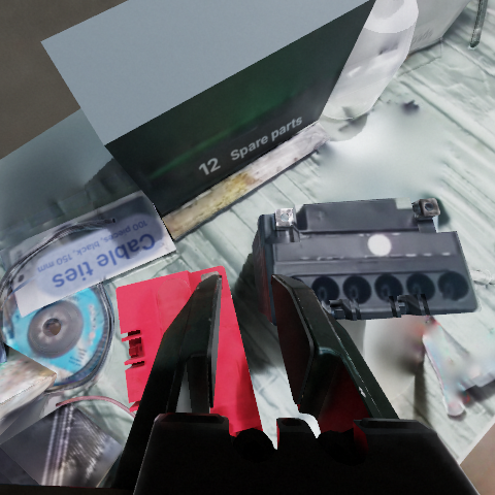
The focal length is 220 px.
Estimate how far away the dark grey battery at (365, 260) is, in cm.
12.8
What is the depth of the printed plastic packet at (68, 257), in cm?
21.7
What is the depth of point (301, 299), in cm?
7.1
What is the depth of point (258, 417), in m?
0.12
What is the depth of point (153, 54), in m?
0.14
